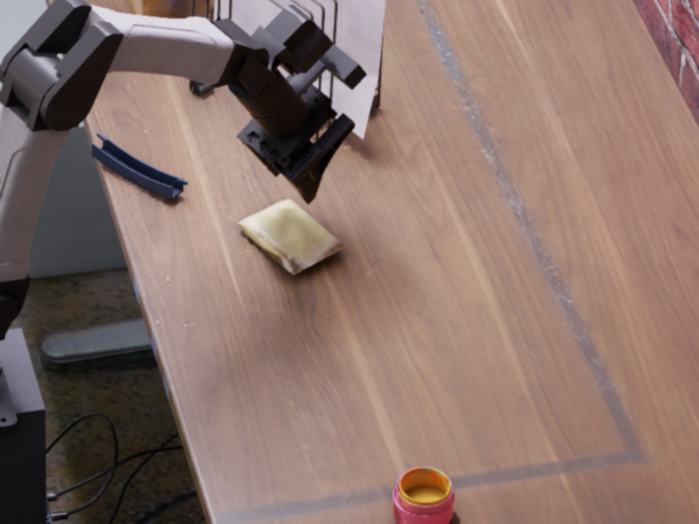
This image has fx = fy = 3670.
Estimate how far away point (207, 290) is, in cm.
423.7
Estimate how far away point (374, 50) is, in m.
4.361
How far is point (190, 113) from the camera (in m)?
4.492
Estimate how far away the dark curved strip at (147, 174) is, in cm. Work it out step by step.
True size ≈ 12.8 cm
Opposite edges: (91, 144), (180, 193)
Size in pixels = √((180 − 91)² + (193 − 144)²) = 102 px
Depth = focal length × true size / size in pixels = 3670 × 12.8 / 102 = 460.5 cm
